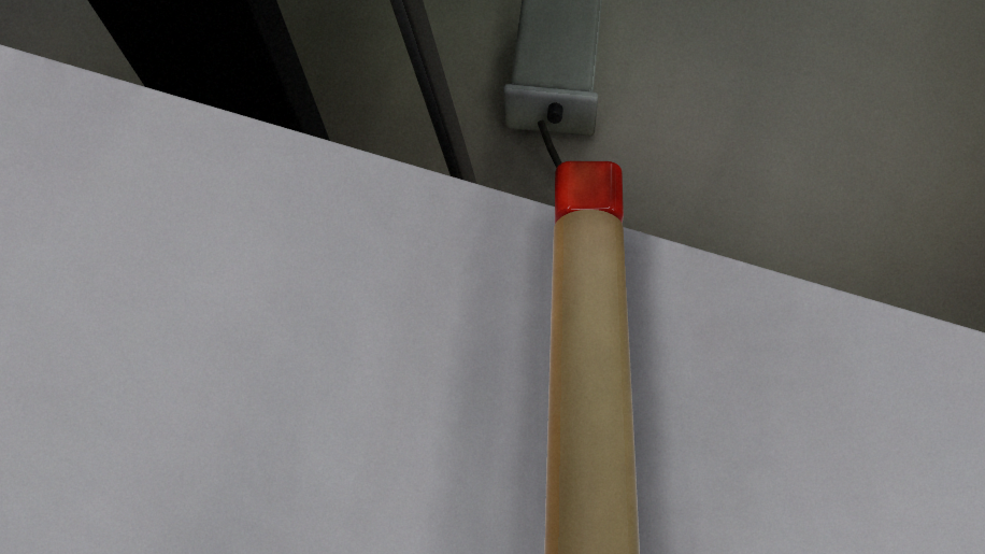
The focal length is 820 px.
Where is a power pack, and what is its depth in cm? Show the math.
Pixel: (548, 86)
Edges: (515, 50), (596, 58)
Apparent size = √((596 − 515)² + (58 − 50)²) = 81 px
Actual size ≈ 9.7 cm
Distance = focal length × actual size / apparent size = 820 × 9.7 / 81 = 98.2 cm
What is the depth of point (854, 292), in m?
0.963
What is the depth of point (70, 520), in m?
0.128
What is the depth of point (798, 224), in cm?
99.1
